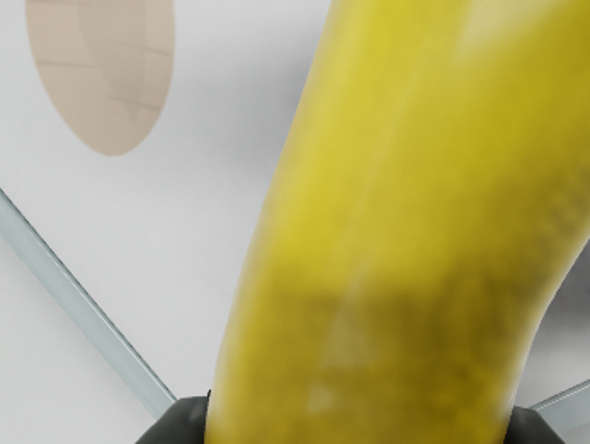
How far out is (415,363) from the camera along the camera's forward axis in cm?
8.4

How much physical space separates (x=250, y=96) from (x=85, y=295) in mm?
60

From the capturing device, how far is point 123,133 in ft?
0.578

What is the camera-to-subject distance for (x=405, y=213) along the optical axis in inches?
3.08

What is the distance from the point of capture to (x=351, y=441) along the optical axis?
87mm

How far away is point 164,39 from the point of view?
16.7 centimetres

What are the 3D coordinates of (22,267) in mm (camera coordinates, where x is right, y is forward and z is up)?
(-63, 209, -11)

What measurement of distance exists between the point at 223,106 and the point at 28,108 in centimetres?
4.2

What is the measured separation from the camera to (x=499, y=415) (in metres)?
0.090

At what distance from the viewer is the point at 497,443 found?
0.308 feet

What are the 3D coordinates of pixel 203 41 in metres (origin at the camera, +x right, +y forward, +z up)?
(-0.016, 0.164, 0.032)

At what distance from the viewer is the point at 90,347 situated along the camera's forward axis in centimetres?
21.2

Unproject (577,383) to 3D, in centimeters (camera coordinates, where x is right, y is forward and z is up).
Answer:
(5.4, 16.3, -3.1)

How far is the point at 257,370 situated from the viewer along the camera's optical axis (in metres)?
0.090

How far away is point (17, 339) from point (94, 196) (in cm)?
5.5
